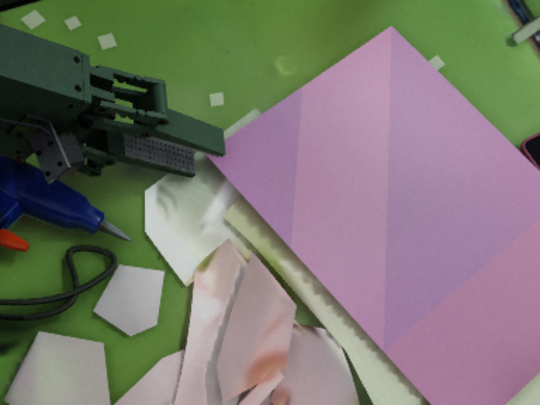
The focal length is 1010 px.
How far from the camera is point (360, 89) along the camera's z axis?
84.8 cm

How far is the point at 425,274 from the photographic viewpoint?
2.557ft

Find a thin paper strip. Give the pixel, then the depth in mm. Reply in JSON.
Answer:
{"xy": [537, 23], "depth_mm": 912}

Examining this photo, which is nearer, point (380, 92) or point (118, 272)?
point (118, 272)

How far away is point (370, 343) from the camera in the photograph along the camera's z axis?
2.487ft

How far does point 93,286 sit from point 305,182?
0.185m

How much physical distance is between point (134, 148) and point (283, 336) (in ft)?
0.600

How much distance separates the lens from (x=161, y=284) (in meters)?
0.769

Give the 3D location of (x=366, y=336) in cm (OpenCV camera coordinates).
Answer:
(7.3, 10.1, 76.0)

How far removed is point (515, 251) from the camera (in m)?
0.797

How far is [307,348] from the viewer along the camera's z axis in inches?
29.67

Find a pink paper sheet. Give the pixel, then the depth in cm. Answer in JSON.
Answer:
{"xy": [335, 173], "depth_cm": 80.9}

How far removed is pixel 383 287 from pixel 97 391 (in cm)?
22.7

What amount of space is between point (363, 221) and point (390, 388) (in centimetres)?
13.3

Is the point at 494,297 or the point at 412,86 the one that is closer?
the point at 494,297

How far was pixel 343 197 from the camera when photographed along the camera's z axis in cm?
80.1

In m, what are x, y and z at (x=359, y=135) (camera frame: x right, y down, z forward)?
(0.073, -0.055, 0.828)

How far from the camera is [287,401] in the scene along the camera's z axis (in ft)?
2.395

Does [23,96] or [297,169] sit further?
[297,169]

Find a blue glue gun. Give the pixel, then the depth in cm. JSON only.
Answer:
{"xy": [20, 196], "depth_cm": 76.2}
